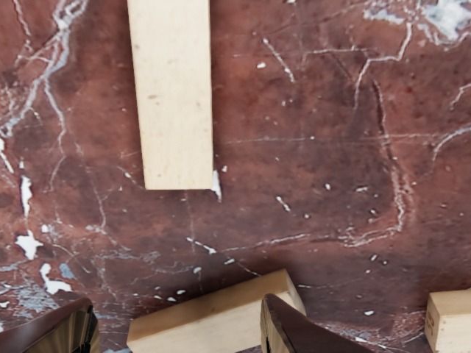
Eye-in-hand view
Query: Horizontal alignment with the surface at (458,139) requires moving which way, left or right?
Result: To grasp the surface at (458,139), the jaws have to slide right.
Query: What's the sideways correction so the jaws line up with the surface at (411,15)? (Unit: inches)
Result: Seen from the wrist camera, the surface at (411,15) is offset from the fingertips by 2.9in to the right.
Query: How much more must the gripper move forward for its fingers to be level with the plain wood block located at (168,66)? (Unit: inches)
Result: The fingertips would draw even with the plain wood block located at (168,66) after a forward move of 1.3in.
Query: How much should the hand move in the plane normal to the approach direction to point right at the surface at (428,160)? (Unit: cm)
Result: To center the surface at (428,160) on the tool axis, the gripper moves 9.1cm to the right and 3.3cm up.
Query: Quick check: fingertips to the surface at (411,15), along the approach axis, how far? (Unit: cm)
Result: Looking down the gripper's axis, the fingertips are behind the surface at (411,15) by 4.2cm.
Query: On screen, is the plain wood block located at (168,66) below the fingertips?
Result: No.
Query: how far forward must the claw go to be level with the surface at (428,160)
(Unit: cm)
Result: The surface at (428,160) lies ahead of the gripper tips, along the gripper axis, by 5.4cm.
